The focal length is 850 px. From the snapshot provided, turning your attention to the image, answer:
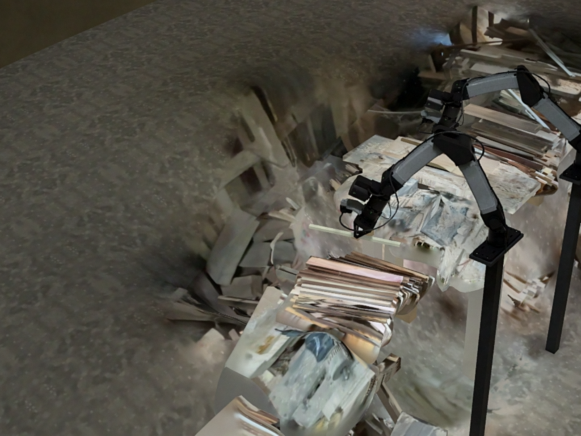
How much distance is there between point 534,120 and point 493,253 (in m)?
0.981

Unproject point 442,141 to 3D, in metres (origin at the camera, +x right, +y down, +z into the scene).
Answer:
(0.457, -0.230, 2.562)

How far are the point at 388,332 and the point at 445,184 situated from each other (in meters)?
0.632

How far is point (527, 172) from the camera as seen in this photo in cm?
333.0

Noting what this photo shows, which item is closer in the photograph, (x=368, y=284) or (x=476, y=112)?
(x=368, y=284)

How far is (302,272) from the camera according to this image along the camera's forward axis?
114.51 inches

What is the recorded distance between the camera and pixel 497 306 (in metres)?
2.926

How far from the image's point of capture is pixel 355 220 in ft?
9.138

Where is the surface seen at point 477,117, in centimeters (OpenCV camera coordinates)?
(80.1, -42.9, 366.0)

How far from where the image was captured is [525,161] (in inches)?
132.59

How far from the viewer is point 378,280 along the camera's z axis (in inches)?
112.28

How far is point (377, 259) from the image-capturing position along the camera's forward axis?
10.161ft

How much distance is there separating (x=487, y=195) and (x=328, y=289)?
0.599 m

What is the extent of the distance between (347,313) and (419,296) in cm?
35.6

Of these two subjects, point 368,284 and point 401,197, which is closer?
point 368,284

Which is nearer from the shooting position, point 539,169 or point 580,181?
point 580,181

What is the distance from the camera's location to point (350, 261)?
3097mm
